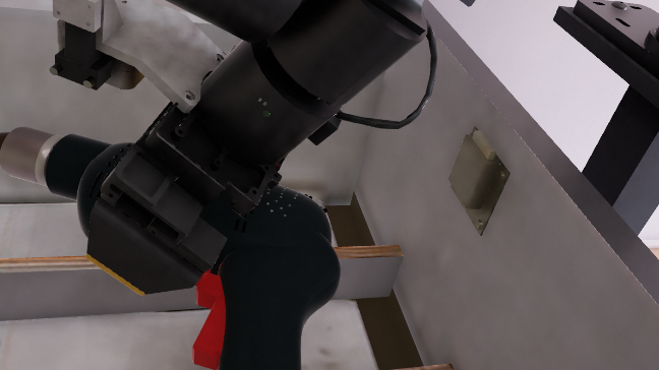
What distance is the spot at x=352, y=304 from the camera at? roughly 441 mm
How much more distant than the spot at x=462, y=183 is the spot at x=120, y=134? roughly 122 mm
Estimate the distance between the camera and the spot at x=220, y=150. roughly 289 mm
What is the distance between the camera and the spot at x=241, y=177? roughly 292 mm
